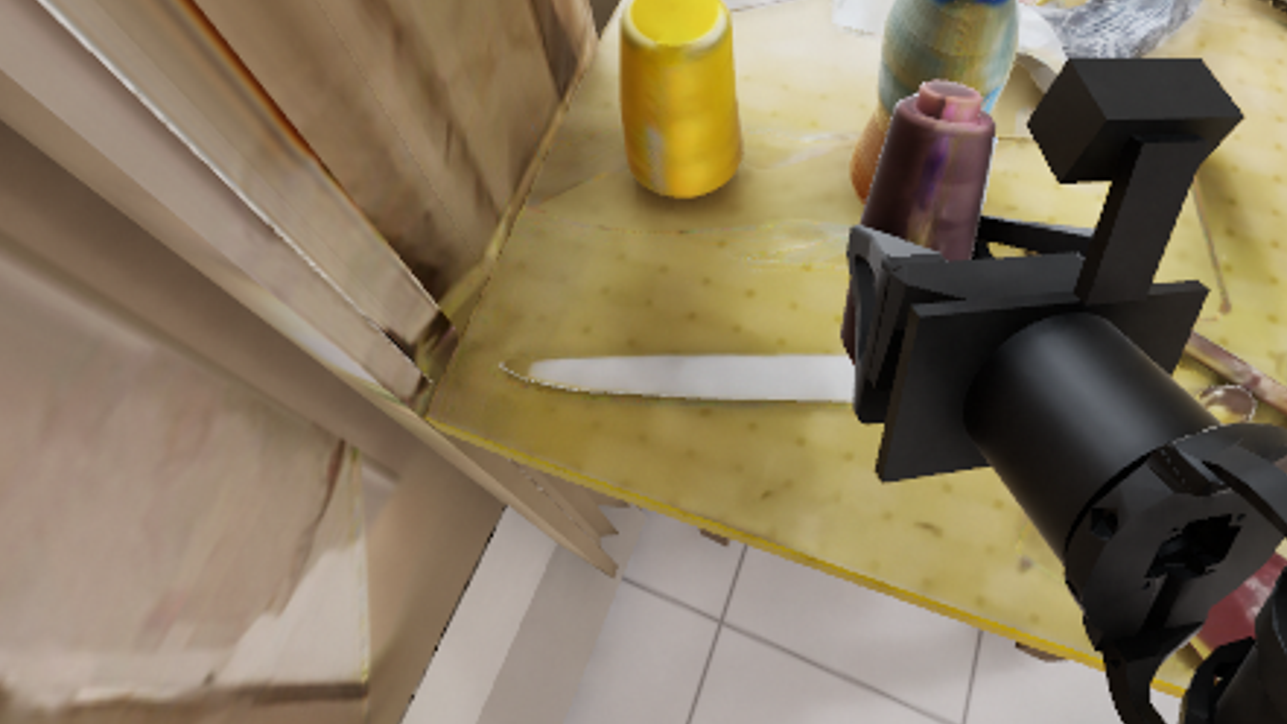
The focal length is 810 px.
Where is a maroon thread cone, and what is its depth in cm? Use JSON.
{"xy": [917, 159], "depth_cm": 29.9}
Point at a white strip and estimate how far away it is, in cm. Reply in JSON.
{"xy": [742, 386], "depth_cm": 42.4}
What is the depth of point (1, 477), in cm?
25.8
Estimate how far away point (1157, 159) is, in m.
0.203
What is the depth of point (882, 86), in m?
0.398
